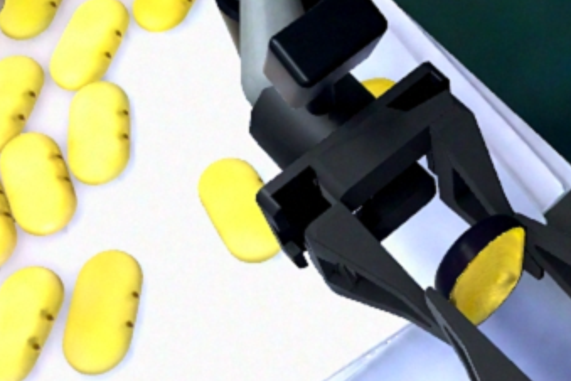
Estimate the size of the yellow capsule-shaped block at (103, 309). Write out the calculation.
Real span ≈ 8.1 cm
Edges: (89, 374), (116, 249)
Span in the image = √((116 - 89)² + (374 - 249)²) = 128 px
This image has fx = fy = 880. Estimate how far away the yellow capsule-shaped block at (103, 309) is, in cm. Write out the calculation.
Depth = focal length × real span / span in the image = 880 × 8.1 / 128 = 55.7 cm
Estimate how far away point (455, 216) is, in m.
0.57
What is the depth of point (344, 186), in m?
0.37
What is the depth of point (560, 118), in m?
1.53
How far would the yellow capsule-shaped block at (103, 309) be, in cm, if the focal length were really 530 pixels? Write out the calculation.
Depth = focal length × real span / span in the image = 530 × 8.1 / 128 = 33.5 cm
